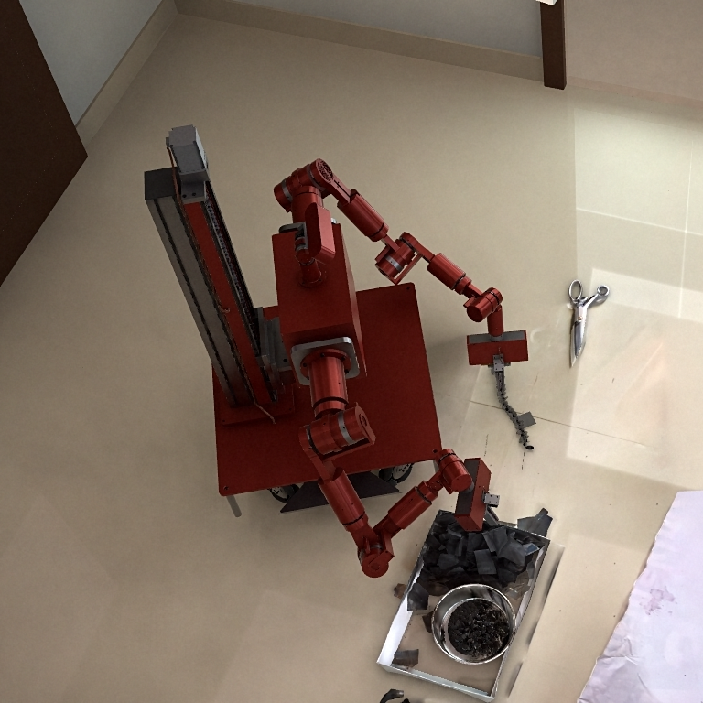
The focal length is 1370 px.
- the steel bowl located at column 481, row 591 - width (meters): 0.21
- estimated depth of the silvery-white tray box located at column 403, row 635 (meters): 3.43
- the steel bowl located at column 481, row 591 distance from lens (meters): 3.45
- the steel scissors located at column 577, row 340 depth (from camera) (meters): 3.89
- range the steel bowl located at column 481, row 591 to the steel scissors located at column 577, row 340 (meters): 0.82
